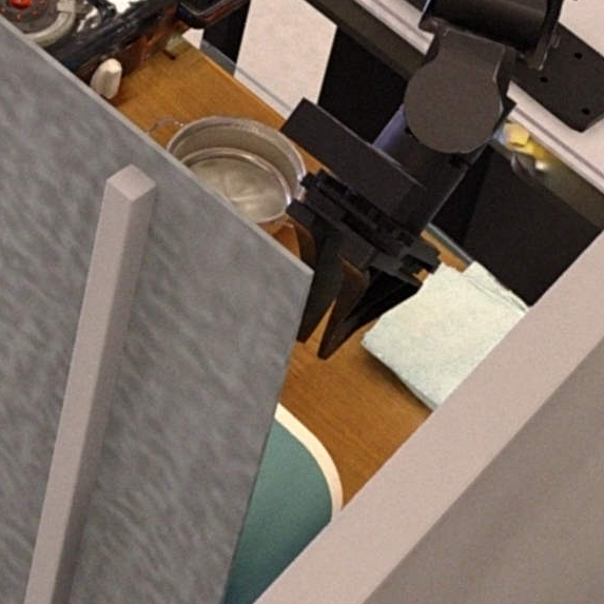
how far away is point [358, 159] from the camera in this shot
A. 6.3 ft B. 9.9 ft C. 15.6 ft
A. 6.3 ft
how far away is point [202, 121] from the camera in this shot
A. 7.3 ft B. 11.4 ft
A. 7.3 ft
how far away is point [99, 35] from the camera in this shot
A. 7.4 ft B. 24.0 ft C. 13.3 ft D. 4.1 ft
A. 7.4 ft
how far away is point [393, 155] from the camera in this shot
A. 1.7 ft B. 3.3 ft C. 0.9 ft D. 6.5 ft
D. 6.5 ft
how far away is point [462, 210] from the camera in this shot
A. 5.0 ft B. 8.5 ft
B. 8.5 ft
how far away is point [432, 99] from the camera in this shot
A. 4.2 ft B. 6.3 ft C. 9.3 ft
B. 6.3 ft
